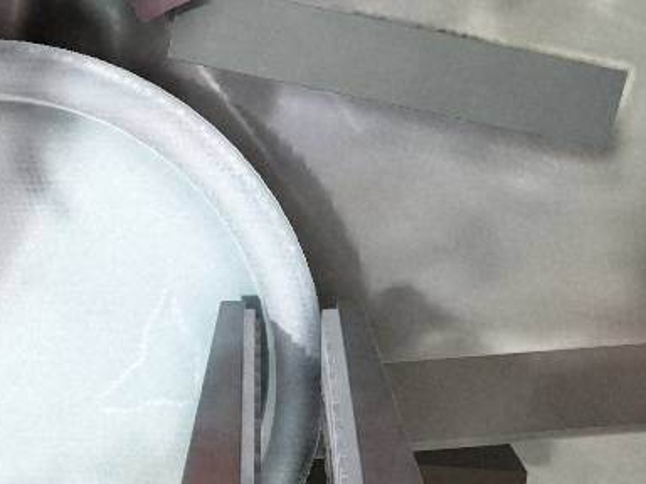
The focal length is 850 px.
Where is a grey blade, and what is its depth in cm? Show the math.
Pixel: (550, 93)
Edges: (173, 18), (617, 110)
Apparent size = √((617 − 173)² + (110 − 18)²) = 453 px
Real size ≈ 9.8 cm
Distance = focal length × real size ÷ apparent size = 850 × 9.8 ÷ 453 = 18.4 cm
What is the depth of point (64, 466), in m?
0.182
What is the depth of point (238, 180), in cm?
16.3
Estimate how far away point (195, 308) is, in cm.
17.6
